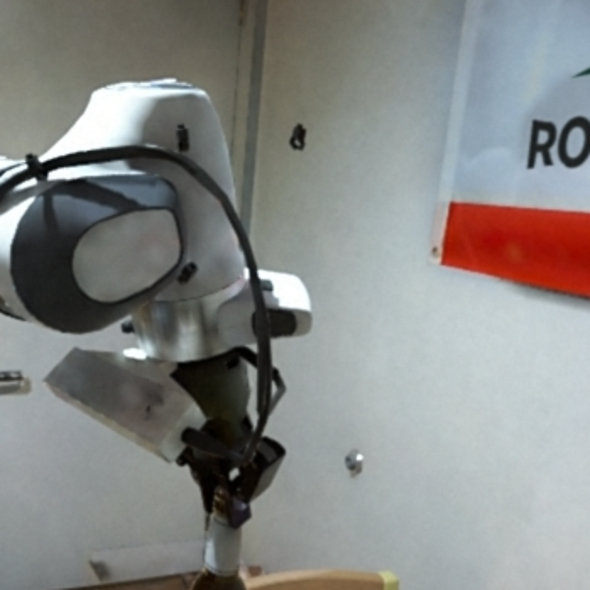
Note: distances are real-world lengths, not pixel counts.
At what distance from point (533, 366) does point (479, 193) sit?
33.8cm

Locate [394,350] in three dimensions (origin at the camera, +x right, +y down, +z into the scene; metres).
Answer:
(0.224, 0.133, 1.438)

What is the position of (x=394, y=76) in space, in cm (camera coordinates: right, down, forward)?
(22.1, -50.7, 146.5)

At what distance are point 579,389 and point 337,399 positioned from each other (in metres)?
0.75

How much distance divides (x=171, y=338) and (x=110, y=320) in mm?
73

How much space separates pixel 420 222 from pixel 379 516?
0.71 metres

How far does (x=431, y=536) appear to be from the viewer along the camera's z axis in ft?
4.28

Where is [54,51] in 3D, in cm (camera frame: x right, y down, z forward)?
(-78.0, -78.6, 185.8)

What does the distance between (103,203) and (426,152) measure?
1.15 metres

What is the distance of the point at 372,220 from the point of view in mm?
1533

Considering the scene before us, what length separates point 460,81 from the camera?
4.140 feet

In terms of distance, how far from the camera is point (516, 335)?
1.12 m

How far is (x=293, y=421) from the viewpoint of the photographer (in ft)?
6.27

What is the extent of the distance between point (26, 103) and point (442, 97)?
130.1 cm

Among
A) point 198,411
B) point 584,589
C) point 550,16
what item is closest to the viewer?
point 198,411

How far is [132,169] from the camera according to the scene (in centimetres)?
32.8

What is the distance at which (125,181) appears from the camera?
0.32 meters

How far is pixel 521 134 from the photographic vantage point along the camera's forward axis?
3.639 ft

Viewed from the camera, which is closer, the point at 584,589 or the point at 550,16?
the point at 584,589

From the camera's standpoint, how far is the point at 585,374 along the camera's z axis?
99.7 cm

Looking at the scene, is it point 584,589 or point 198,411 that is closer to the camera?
point 198,411

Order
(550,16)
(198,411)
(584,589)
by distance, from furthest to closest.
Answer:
(550,16), (584,589), (198,411)
